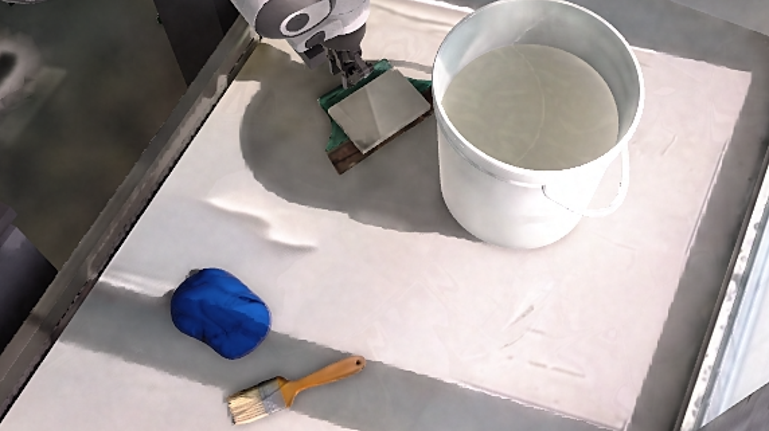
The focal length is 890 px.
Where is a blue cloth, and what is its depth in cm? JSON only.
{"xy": [211, 314], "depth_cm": 117.0}
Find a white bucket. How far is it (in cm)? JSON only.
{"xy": [555, 113], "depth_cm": 114.6}
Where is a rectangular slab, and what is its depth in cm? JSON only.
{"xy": [373, 118], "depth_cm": 133.9}
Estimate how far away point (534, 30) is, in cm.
117.4
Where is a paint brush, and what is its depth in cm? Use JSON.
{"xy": [262, 392], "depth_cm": 115.1}
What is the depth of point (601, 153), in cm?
111.3
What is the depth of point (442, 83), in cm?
114.8
